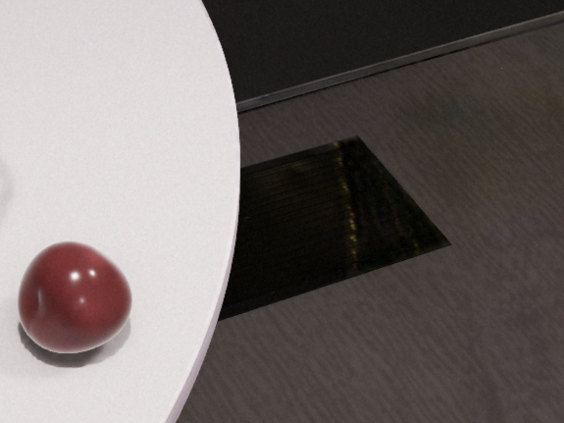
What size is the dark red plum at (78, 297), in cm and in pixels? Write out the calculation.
Real span ≈ 5.4 cm
Endpoints: (17, 297), (132, 297)
Span in the image = 132 - 17 = 115 px
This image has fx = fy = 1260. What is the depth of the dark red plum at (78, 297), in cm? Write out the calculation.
Depth = focal length * real span / span in the image = 1260 * 5.4 / 115 = 59.2 cm
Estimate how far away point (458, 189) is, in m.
1.84
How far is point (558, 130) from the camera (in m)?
1.96
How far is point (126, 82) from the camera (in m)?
0.77
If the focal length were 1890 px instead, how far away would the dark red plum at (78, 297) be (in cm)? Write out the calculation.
Depth = focal length * real span / span in the image = 1890 * 5.4 / 115 = 88.7 cm
